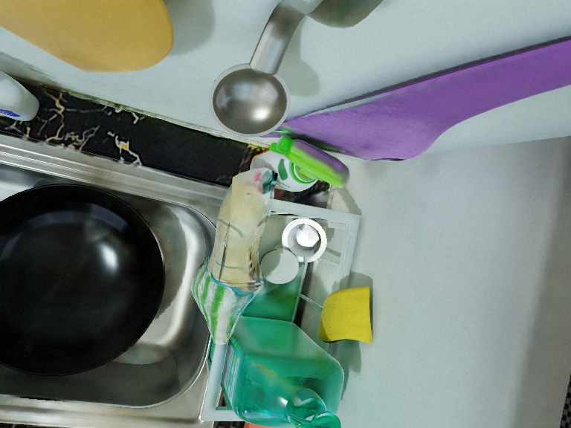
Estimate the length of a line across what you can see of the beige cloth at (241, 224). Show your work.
Physical size ≈ 15.0 cm
Opposite edges: (233, 283), (250, 169)
Size in the image = √((250 − 233)² + (283 − 169)²) = 115 px
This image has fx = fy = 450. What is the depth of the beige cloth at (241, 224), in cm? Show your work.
Depth = focal length × physical size / size in the image = 450 × 15.0 / 115 = 58.7 cm
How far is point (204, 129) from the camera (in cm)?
68.4
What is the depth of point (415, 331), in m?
0.479
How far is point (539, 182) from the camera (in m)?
0.370
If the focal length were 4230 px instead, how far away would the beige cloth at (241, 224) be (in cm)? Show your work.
Depth = focal length × physical size / size in the image = 4230 × 15.0 / 115 = 551.7 cm
